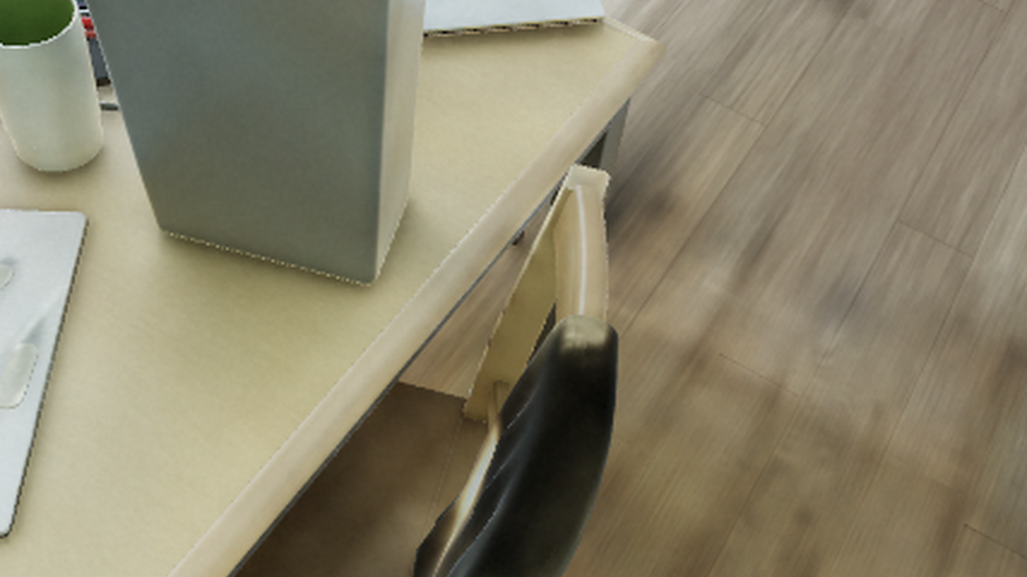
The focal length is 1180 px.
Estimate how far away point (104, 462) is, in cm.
87.3
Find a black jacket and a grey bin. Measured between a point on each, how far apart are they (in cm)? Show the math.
Black jacket: pixel (518, 558), depth ≈ 75.2 cm
Grey bin: pixel (208, 46), depth ≈ 80.8 cm
Offset across the image ≈ 39.8 cm
Depth offset = 80.8 − 75.2 = 5.6 cm
Straight-line distance = √(offset across the image² + depth offset²) = √(39.8² + 5.6²) = 40.2 cm
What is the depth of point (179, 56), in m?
0.82
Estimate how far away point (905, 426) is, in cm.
192.8
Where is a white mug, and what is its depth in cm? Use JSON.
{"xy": [32, 104], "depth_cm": 96.1}
